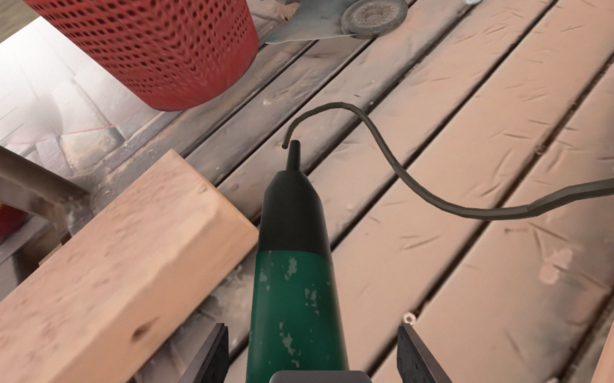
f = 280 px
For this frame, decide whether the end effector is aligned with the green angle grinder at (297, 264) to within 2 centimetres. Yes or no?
no
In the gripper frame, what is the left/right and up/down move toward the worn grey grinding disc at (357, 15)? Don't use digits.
right by six centimetres; up by twenty-eight centimetres
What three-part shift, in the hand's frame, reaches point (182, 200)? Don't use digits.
left by nine centimetres; up by seven centimetres; forward by five centimetres
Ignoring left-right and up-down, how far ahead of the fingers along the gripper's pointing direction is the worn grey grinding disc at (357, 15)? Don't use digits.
twenty-five centimetres
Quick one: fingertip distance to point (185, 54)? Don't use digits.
thirty-two centimetres
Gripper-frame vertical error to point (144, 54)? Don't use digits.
up by twenty-one centimetres
